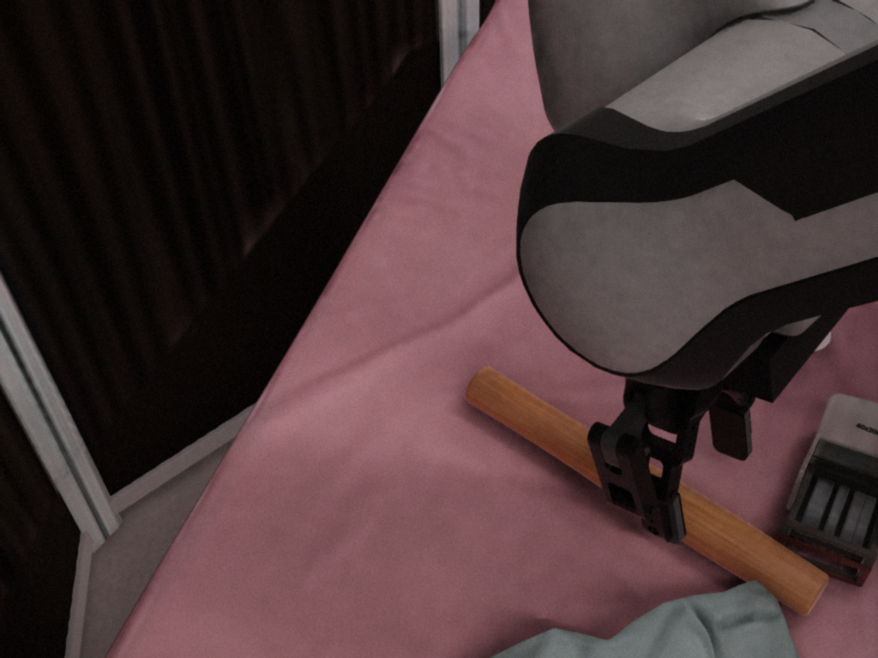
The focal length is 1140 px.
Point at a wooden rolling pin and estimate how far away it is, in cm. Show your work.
Position in the image: (760, 561)
Endpoints: (730, 571), (756, 528)
Size in the image = sqrt((756 - 730)^2 + (571 - 528)^2) = 50 px
Real size ≈ 2.9 cm
Distance from the camera = focal length * real size / size in the image = 1140 * 2.9 / 50 = 66.1 cm
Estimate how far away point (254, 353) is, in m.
1.513
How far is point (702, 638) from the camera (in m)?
0.576
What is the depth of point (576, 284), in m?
0.364
